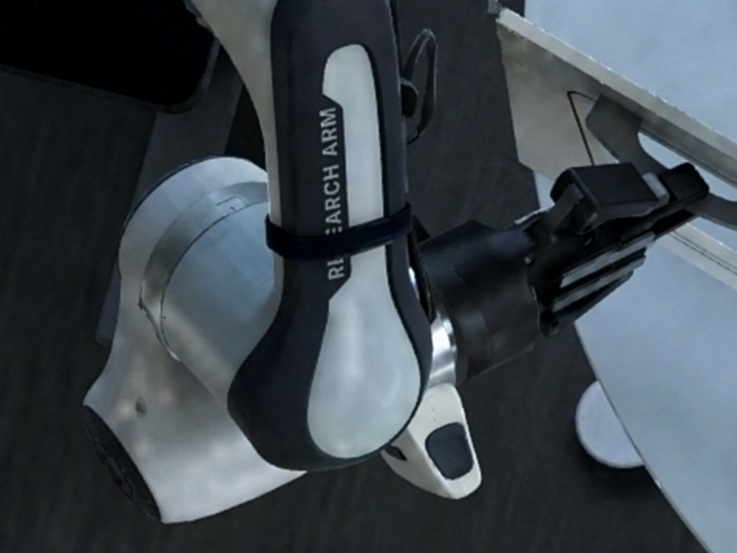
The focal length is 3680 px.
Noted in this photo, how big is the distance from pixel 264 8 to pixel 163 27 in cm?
56.9

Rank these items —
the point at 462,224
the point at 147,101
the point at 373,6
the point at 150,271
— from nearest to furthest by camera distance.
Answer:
the point at 373,6
the point at 150,271
the point at 462,224
the point at 147,101

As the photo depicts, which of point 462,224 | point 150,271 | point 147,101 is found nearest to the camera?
point 150,271

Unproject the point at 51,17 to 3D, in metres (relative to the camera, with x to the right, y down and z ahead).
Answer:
(-0.188, -0.153, 2.184)

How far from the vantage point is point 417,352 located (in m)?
1.711

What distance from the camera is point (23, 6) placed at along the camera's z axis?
2187 mm

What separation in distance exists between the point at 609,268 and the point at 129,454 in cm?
29.4

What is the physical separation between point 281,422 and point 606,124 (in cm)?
33.9

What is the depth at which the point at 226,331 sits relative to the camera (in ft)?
5.620

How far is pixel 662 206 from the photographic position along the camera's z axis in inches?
75.67

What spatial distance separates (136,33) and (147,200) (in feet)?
1.377

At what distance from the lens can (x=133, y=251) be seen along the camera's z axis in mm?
1772

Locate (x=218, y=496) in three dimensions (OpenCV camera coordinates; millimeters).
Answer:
(-74, 108, 1810)

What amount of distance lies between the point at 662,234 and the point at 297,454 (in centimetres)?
31.7

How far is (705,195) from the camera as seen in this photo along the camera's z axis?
1933 millimetres

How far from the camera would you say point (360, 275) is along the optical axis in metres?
1.676

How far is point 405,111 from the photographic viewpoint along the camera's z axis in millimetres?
1693

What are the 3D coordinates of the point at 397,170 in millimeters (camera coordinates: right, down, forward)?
(13, -48, 1667)

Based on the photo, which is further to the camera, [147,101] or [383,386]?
[147,101]

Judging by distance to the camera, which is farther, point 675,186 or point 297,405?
point 675,186

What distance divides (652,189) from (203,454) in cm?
28.9

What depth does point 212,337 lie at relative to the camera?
1.721 m
